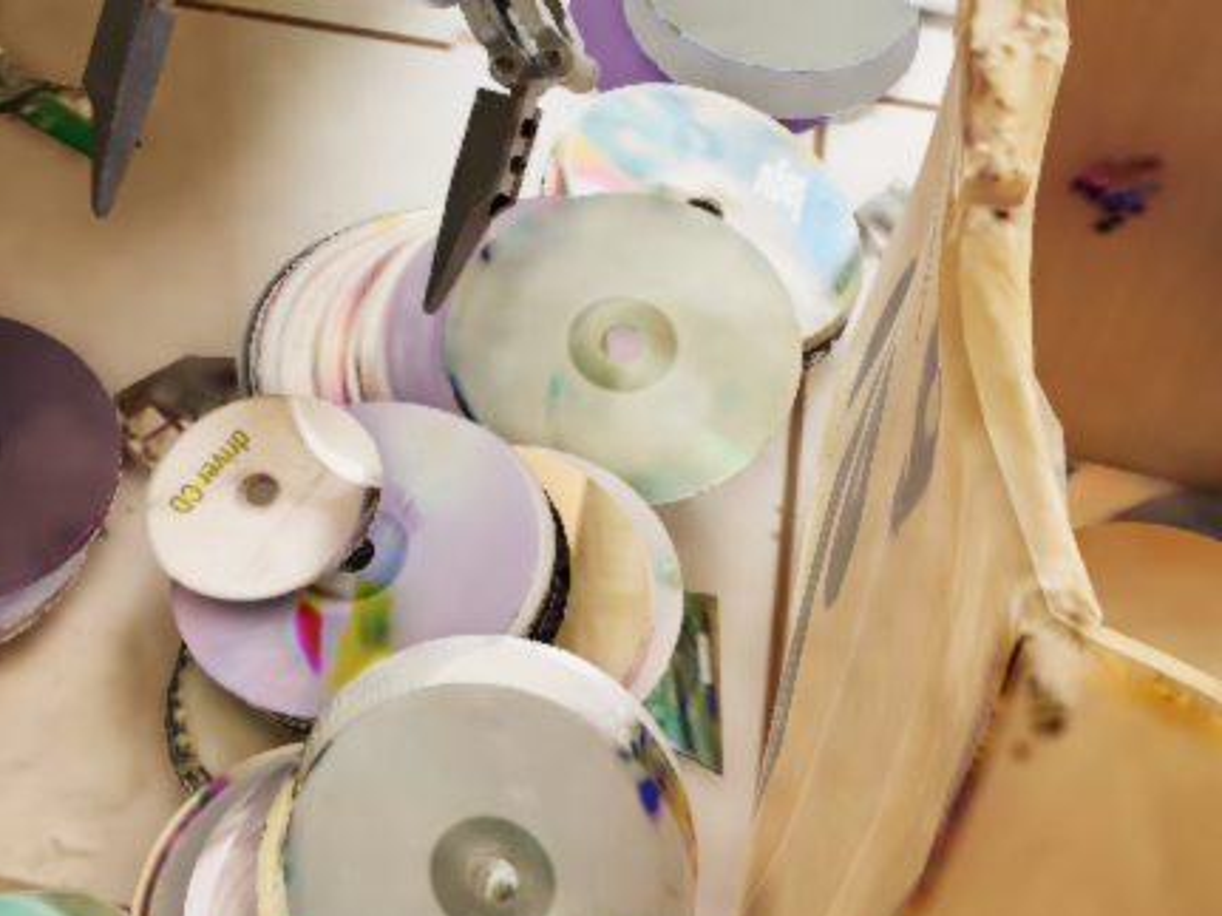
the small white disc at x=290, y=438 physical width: 80 millimetres
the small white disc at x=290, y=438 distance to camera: 849 millimetres
